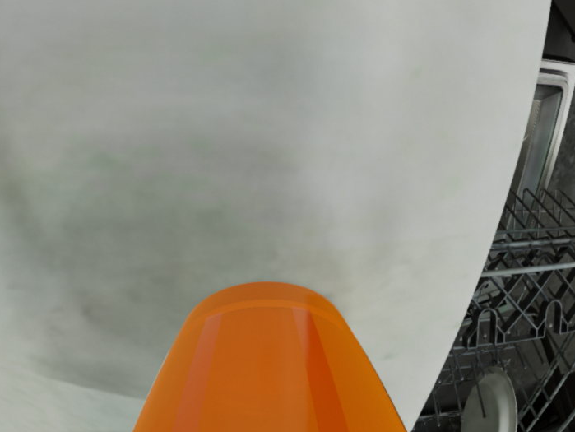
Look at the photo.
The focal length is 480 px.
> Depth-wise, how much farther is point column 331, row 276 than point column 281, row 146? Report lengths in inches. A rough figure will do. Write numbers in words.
one inch
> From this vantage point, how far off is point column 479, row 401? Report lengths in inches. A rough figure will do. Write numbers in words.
twenty-five inches
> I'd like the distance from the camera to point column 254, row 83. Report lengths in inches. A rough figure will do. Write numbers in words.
four inches
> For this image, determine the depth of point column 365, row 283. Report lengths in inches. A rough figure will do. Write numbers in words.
five inches
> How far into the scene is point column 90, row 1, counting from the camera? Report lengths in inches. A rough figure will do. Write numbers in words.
three inches
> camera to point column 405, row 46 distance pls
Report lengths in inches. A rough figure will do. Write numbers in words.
four inches
